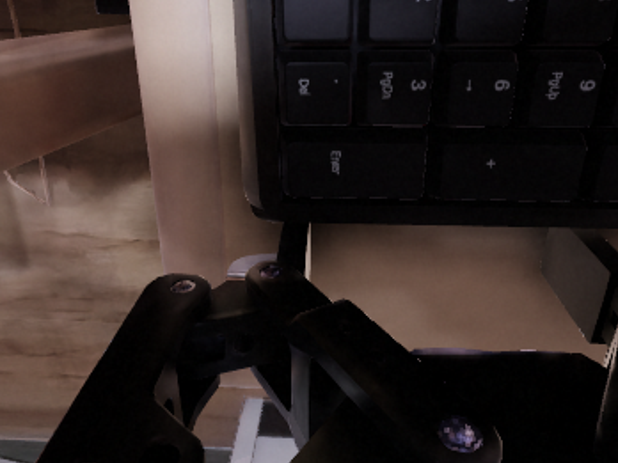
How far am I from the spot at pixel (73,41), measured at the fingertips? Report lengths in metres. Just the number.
0.147
